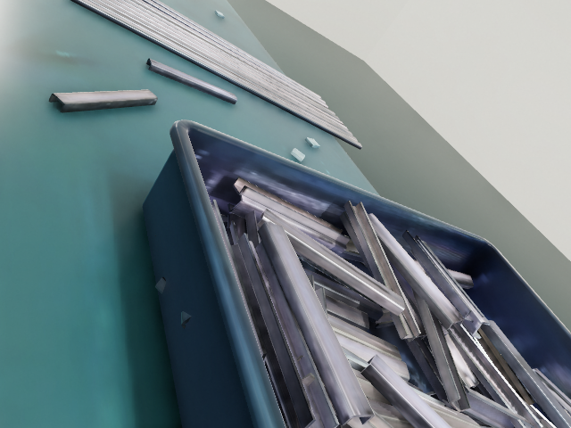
[request] depth from camera for the silver metal tube at pixel (276, 245)
[reply] The silver metal tube at pixel (276, 245) sits about 175mm away.
[request] Please tell me whether the grey metal bar at pixel (213, 91) or the spot at (74, 295) is farther from the camera.
[reply] That would be the grey metal bar at pixel (213, 91).
[request] The spot at (434, 268) and the spot at (285, 258): which of them is farther from the lens?
[reply] The spot at (434, 268) sits farther back.
[request] What's the distance from my viewpoint to the spot at (128, 400)?
[reply] About 149mm.
